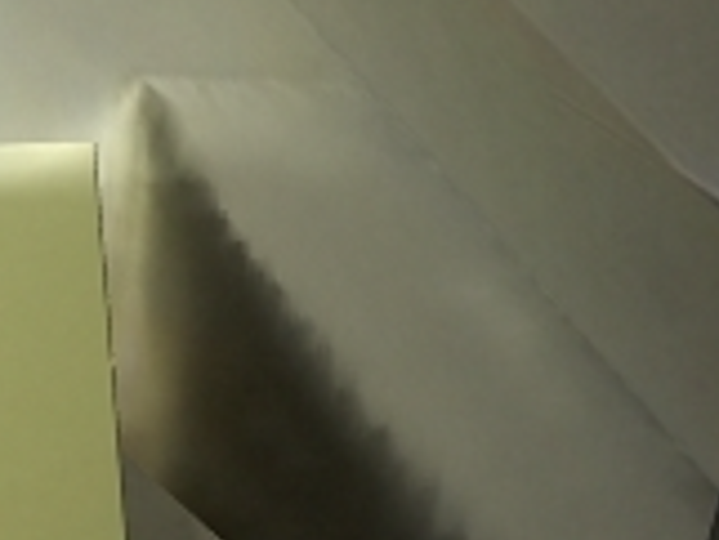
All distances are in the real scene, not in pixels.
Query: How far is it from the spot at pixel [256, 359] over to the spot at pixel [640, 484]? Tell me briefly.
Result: Around 27 cm.
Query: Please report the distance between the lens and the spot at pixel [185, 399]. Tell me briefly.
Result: Roughly 221 cm.
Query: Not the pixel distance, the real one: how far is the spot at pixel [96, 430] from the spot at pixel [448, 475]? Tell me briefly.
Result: Estimated: 21 cm.
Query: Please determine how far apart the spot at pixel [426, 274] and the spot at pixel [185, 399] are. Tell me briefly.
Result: I'd say 28 cm.
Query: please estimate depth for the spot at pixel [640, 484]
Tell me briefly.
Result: 193 cm from the camera.
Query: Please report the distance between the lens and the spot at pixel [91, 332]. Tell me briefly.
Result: 195 cm, roughly.
